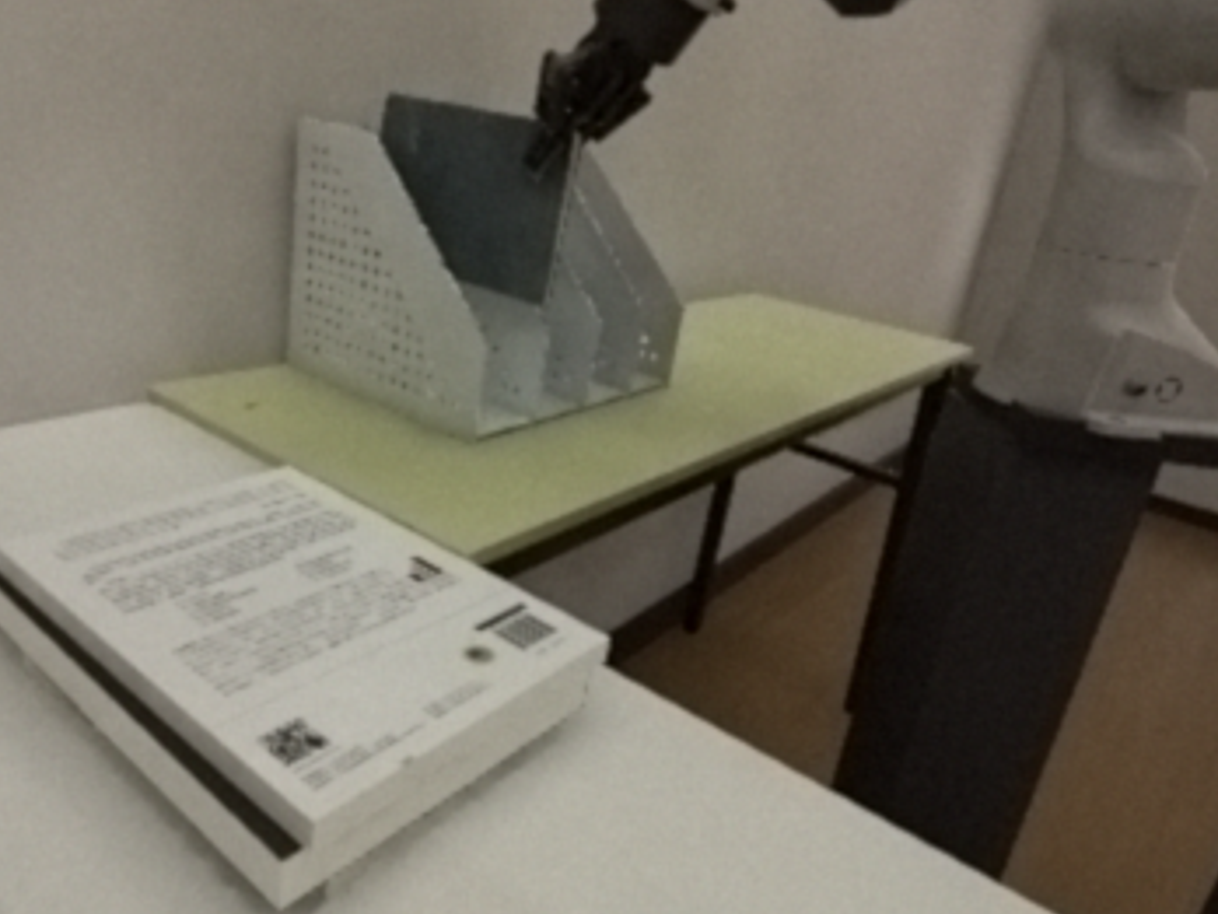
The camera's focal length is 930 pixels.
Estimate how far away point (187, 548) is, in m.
0.491
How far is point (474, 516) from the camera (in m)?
0.657
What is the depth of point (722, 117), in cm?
147.8
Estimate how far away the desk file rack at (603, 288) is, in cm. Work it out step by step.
Actual size: about 41.9 cm
Edge pixels: (291, 268), (682, 313)
Apparent size = sqrt((682 - 291)^2 + (313 - 268)^2) = 394 px
Distance from the camera = focal length * actual size / apparent size = 930 * 41.9 / 394 = 98.9 cm
